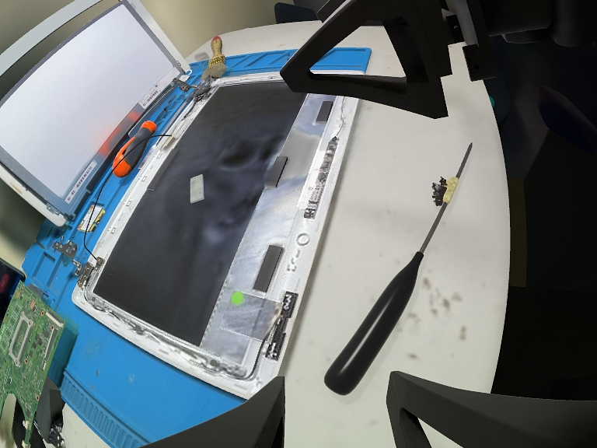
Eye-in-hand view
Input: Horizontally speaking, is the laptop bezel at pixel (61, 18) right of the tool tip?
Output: No.
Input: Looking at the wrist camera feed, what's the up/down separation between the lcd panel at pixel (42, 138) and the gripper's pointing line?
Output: Up: 139 millimetres.
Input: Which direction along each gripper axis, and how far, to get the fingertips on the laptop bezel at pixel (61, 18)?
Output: Left: 300 millimetres, up: 298 millimetres and forward: 136 millimetres.
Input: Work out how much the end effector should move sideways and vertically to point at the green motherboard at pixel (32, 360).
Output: Left: 239 millimetres and down: 62 millimetres.
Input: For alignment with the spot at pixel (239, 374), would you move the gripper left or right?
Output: Left.
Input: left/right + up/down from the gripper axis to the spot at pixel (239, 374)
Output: Left: 47 millimetres and down: 32 millimetres.
